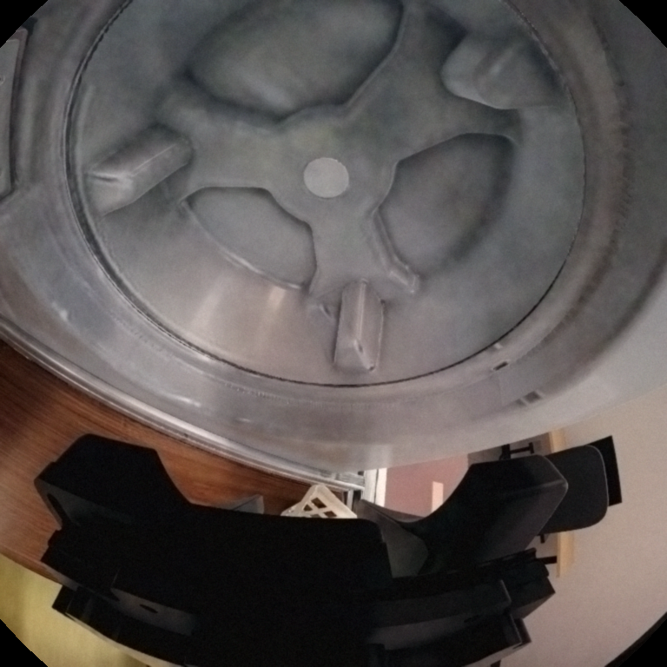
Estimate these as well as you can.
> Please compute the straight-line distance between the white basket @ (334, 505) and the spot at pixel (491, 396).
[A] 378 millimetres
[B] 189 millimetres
B
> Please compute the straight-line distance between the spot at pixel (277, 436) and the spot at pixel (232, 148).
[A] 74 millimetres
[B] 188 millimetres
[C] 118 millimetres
B
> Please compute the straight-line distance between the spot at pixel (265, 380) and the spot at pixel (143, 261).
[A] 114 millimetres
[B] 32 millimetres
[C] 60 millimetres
A
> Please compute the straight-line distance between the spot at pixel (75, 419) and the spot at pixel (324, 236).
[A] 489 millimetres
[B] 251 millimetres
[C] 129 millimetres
B
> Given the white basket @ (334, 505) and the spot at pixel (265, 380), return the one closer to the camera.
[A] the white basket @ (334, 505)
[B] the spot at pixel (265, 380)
B
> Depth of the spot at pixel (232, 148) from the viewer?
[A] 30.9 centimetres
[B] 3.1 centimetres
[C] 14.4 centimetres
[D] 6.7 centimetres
C
